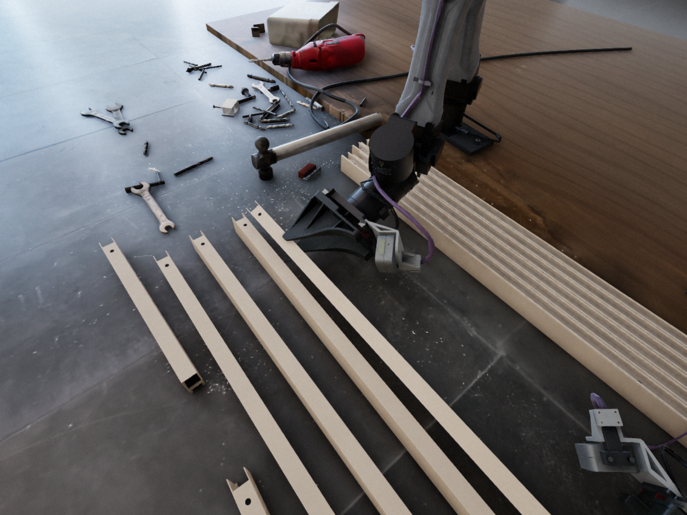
What's the camera depth reading for the hammer located at (263, 168)? Tell me briefly.
Answer: About 683 millimeters.
what is distance of the red electric drill located at (354, 51) to the camera
Tell me briefly.
Answer: 952 millimeters from the camera.
How far does the camera sit from the spot at pixel (139, 375)? Answer in a sentence.
Answer: It's roughly 457 millimeters from the lens.
distance from camera to the spot at pixel (338, 447)? Tell me briefly.
Answer: Around 378 millimeters.
Is the separation between the spot at pixel (260, 455) and the camera under 560 millimeters?
Answer: yes
Quick sanity check: the spot at pixel (648, 345) more than 890 millimeters out from the camera?
Answer: no
Which of these two is further from the camera: the spot at pixel (398, 74), the spot at pixel (631, 256)? Answer in a sentence.
Answer: That would be the spot at pixel (398, 74).
